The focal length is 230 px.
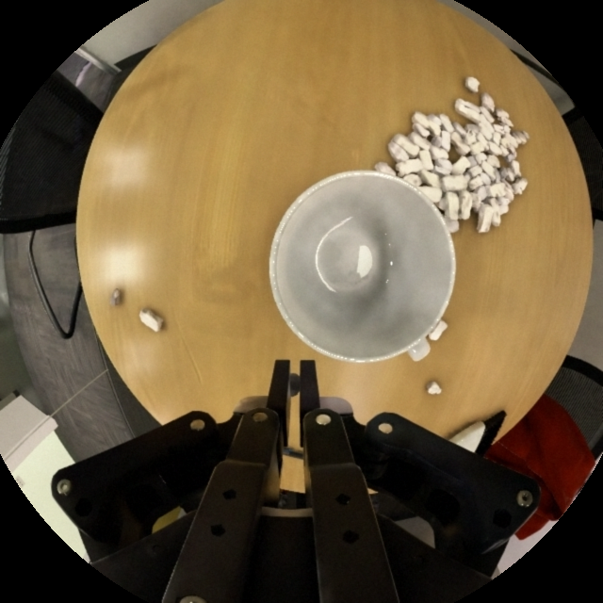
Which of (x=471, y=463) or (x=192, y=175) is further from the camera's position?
(x=192, y=175)

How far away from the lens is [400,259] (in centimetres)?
19.6

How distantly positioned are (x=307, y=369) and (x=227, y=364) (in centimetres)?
17.8

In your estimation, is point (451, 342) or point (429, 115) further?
point (451, 342)

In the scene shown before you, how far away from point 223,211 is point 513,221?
34.4 centimetres

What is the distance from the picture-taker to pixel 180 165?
19.3 cm

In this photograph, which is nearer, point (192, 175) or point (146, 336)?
point (192, 175)

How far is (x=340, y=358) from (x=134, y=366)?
0.286m

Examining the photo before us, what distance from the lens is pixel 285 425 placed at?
0.244ft

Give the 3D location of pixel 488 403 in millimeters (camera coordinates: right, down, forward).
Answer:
(303, 166, 265)

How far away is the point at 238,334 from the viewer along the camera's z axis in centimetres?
23.8

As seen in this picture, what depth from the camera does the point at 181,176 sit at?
0.643 feet

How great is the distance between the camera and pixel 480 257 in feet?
0.690

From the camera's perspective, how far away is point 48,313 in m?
0.373

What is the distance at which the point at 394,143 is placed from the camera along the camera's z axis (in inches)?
6.96

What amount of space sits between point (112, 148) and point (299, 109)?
240mm

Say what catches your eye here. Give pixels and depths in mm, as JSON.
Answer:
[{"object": "white mug", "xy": [354, 250], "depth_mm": 206}]

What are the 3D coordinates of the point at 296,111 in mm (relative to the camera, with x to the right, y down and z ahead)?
(-5, -189, 178)
